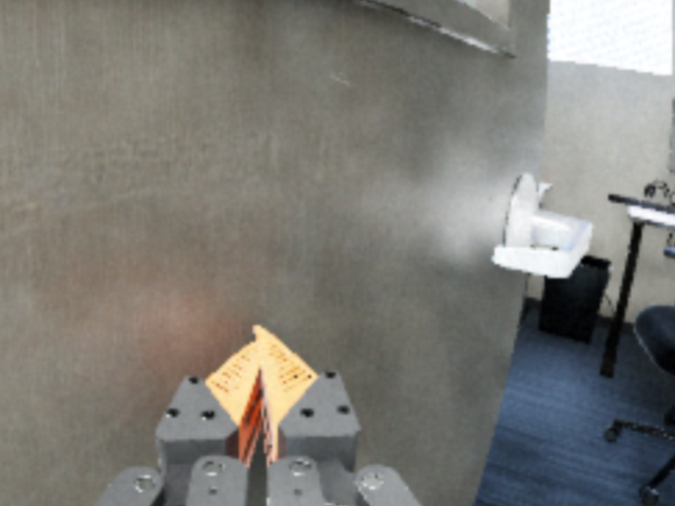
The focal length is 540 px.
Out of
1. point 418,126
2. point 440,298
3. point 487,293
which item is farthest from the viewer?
point 487,293

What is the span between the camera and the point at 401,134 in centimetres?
26.9

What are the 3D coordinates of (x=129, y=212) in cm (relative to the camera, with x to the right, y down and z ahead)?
(-5.9, -1.2, 14.5)

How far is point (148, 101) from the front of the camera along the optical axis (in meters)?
0.14

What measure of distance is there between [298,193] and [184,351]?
7.5cm

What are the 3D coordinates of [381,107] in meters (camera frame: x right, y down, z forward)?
(0.022, -0.068, 0.248)

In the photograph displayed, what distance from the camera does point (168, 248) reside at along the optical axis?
0.524 ft

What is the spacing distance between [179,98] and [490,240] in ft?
1.06

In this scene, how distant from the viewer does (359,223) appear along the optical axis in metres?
0.25

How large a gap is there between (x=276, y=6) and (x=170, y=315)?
4.45 inches

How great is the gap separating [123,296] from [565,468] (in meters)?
1.89

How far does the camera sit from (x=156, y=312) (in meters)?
0.16

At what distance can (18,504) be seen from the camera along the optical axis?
125mm

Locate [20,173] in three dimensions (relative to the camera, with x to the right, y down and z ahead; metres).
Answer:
(-0.076, -0.021, 0.115)

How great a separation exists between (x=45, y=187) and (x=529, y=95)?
43.5 centimetres

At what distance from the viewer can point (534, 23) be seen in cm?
44.7

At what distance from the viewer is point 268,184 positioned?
193 mm

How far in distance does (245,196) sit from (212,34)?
5.6 cm

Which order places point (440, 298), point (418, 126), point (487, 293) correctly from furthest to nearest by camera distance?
point (487, 293)
point (440, 298)
point (418, 126)

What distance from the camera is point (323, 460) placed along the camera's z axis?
0.14m

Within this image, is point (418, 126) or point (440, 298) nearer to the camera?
point (418, 126)
